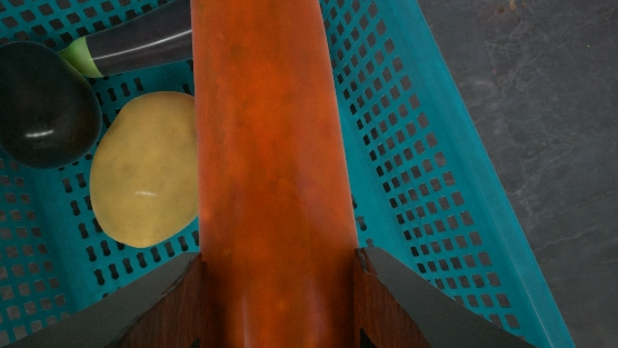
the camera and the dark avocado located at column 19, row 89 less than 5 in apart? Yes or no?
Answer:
No.
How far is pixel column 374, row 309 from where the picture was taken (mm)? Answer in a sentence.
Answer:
In camera coordinates, pixel column 374, row 309 has a depth of 74 mm.
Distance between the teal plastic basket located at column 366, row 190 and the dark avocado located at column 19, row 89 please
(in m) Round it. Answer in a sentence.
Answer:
The dark avocado located at column 19, row 89 lies at a distance from the teal plastic basket located at column 366, row 190 of about 0.21 m.
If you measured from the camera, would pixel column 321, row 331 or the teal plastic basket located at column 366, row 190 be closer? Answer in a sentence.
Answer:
Of the two, pixel column 321, row 331 and the teal plastic basket located at column 366, row 190, the one nearest the camera is pixel column 321, row 331.
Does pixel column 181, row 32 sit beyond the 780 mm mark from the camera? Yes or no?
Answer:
No.
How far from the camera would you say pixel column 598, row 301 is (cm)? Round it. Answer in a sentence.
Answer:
Along the camera's viewing axis, pixel column 598, row 301 is 36 cm out.
